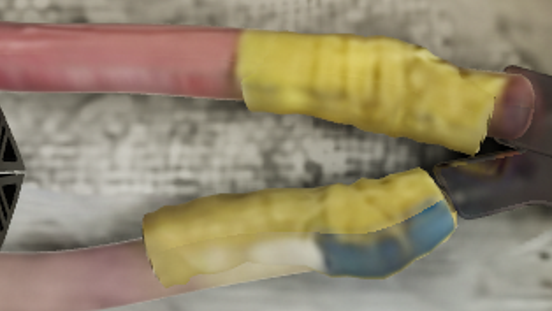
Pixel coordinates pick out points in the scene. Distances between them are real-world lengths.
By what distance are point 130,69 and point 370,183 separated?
5.2 cm

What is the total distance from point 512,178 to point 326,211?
0.125 ft

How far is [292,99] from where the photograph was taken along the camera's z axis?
0.195m

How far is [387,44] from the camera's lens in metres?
0.193

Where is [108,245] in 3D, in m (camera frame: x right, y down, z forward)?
(-0.034, 0.018, 0.207)

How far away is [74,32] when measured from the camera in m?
0.201

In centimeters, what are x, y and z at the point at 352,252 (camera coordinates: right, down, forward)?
(1.5, 1.9, 19.1)

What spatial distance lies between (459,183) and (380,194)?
1.7 centimetres

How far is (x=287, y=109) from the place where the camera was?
0.198 m

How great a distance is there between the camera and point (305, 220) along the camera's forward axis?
0.635 ft

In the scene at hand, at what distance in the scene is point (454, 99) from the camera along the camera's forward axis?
189 mm

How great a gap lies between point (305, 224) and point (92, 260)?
44 mm

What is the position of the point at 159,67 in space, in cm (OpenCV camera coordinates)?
(-2.3, -1.7, 19.7)

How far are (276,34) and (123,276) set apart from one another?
0.057 metres

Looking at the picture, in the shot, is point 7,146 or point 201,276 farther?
point 201,276

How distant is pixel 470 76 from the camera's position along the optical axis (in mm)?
191

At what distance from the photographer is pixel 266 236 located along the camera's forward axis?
0.195 metres

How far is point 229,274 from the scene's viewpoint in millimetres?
200

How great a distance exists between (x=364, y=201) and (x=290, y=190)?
0.017 meters
